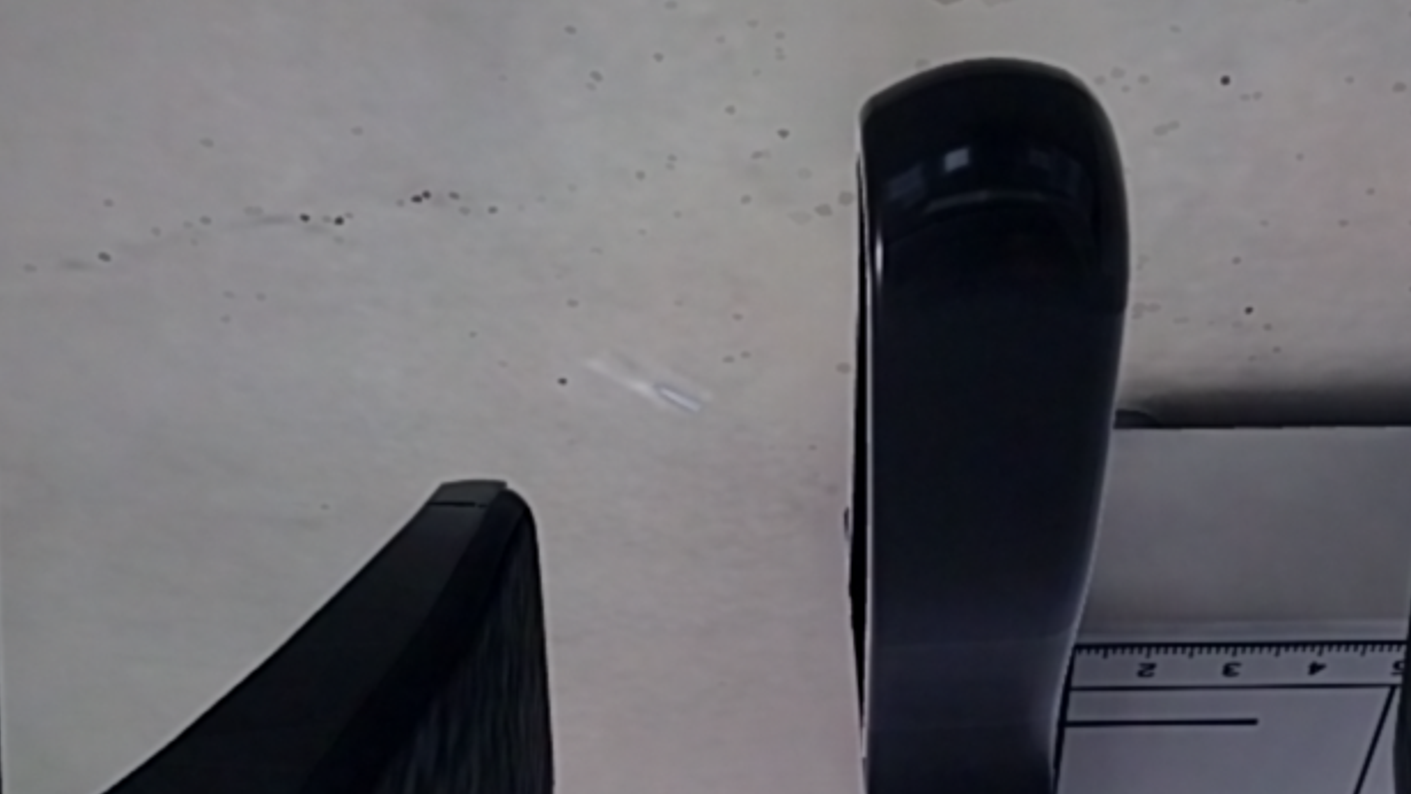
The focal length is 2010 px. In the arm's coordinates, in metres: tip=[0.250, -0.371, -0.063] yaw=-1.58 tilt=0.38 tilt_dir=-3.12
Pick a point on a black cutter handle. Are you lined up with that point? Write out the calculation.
Black cutter handle: at (955, 283)
Going straight down, the gripper lands at: (954, 308)
Error right in the image ≈ 0.000 m
Error up in the image ≈ 0.002 m
Image right, in the arm's axes = (cos(yaw), sin(yaw)) = (cos(-1.58), sin(-1.58)) = (-0.009, -1.000)
Image up, in the arm's axes = (-sin(yaw), cos(yaw)) = (1.000, -0.009)
Move = error right · image right + error up · image up = 0.000 · (-0.009, -1.000) + 0.002 · (1.000, -0.009) = (0.002, 0.000) m
Target = tip + move = (0.250, -0.371) + (0.002, 0.000) = (0.252, -0.371) m
Length of the move = √(0.002² + 0.000²) = 0.002 m
Lined up (within 0.02 m)? 0.002 < 0.02, so yes
